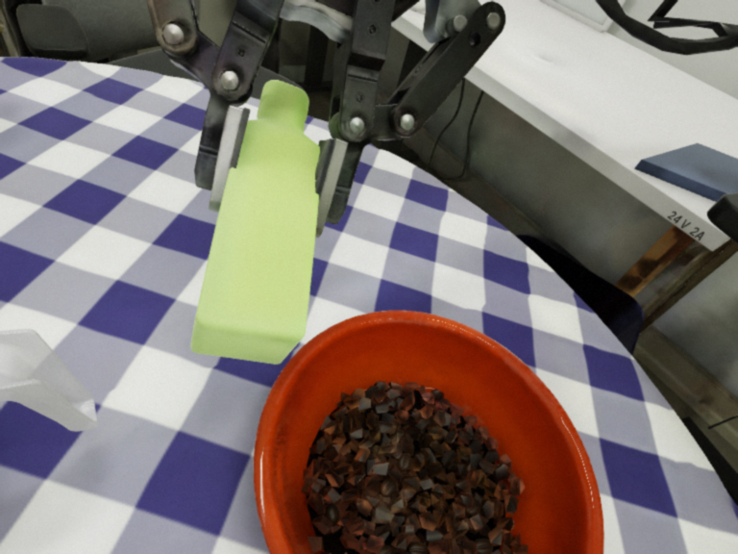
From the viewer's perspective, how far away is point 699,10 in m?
1.064

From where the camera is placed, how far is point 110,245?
1.000ft

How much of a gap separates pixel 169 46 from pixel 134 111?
361 millimetres

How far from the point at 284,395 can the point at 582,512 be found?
14.9cm

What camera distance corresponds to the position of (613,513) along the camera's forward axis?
25.4cm

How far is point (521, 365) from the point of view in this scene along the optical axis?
0.791 ft

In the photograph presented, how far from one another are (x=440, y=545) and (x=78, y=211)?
1.094ft

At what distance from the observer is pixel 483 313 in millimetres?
344

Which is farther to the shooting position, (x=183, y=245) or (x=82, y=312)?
(x=183, y=245)

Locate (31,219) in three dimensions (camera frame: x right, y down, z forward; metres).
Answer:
(-0.245, -0.041, 0.305)

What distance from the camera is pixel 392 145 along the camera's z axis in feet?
5.871

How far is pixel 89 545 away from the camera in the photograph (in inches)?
7.42

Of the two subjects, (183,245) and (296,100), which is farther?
(183,245)

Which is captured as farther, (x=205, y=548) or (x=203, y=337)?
(x=205, y=548)

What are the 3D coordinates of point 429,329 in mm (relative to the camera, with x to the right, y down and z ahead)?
(36, 31, 251)

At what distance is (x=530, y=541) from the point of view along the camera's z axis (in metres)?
0.209

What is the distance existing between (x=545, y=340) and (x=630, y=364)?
7.4cm
